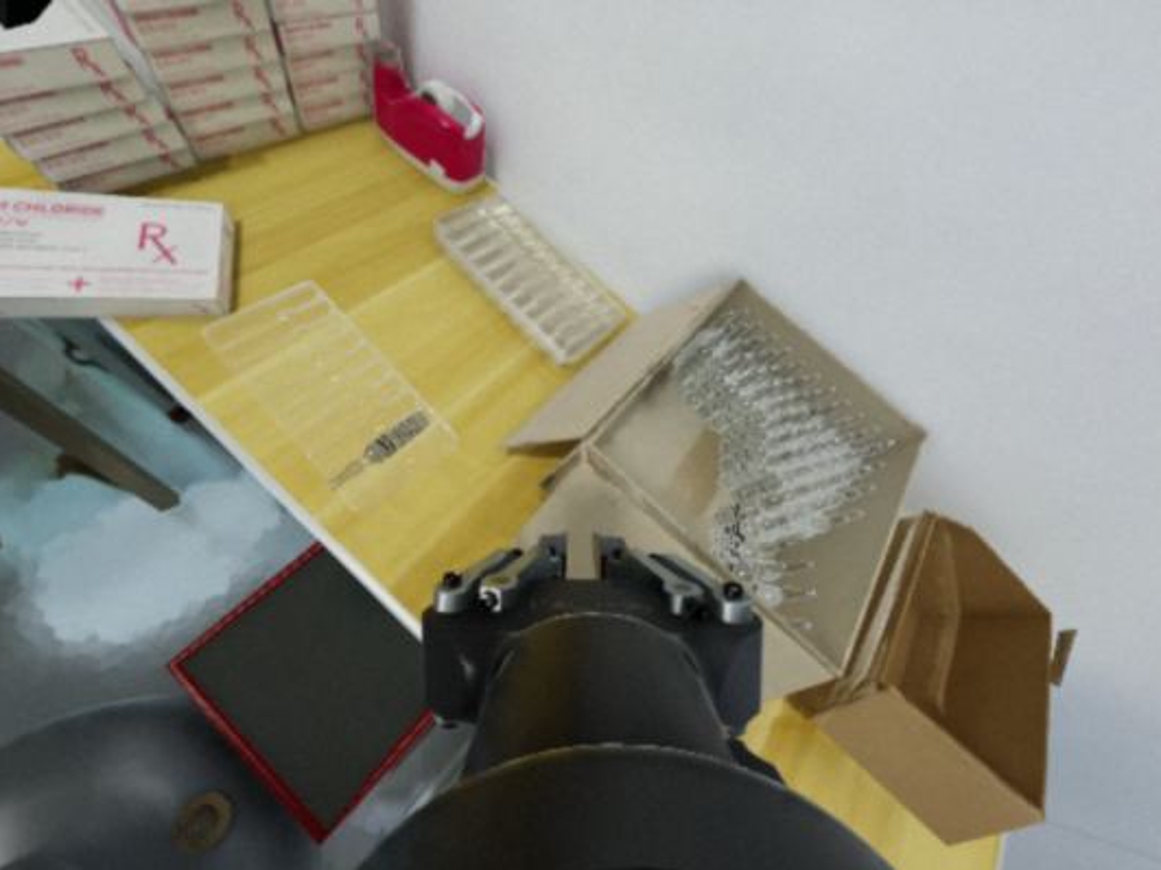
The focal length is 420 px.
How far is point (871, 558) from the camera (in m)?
0.312
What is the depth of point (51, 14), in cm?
28.8
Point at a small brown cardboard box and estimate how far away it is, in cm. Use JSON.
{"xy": [917, 694], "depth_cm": 38.4}
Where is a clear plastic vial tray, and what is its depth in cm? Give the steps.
Position in the image: (322, 390)
Opposite edges: (256, 304), (412, 480)
Apparent span = sqrt((412 - 256)**2 + (480 - 304)**2) = 235 px
Real span ~ 21.0 cm
Distance from the camera = focal length * real span / apparent span = 420 * 21.0 / 235 = 37.5 cm
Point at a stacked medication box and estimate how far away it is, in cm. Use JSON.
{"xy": [16, 114], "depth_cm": 29.4}
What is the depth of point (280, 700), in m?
0.663
